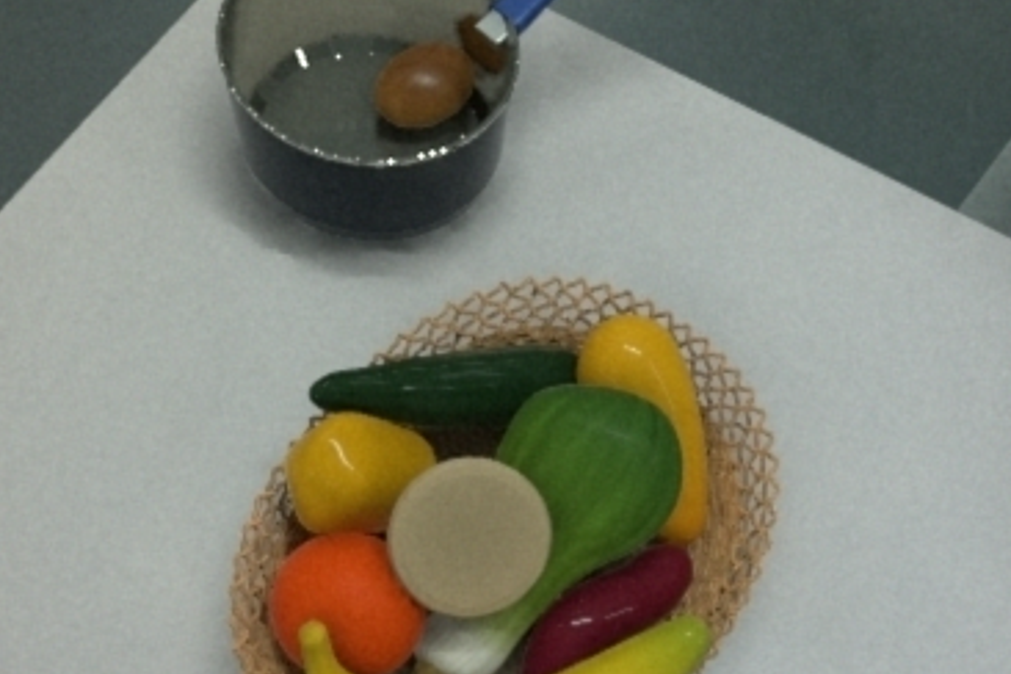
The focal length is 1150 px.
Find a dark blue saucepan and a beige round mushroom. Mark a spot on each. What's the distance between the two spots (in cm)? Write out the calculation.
Dark blue saucepan: pixel (343, 1), depth ≈ 71.9 cm
Beige round mushroom: pixel (446, 556), depth ≈ 54.7 cm
Difference across the image ≈ 34.8 cm
Depth difference = 71.9 - 54.7 = 17.2 cm
Straight-line distance = √(difference across the image² + depth difference²) = √(34.8² + 17.2²) = 38.8 cm
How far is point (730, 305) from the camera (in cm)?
72.4
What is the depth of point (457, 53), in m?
0.716
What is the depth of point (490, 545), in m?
0.551
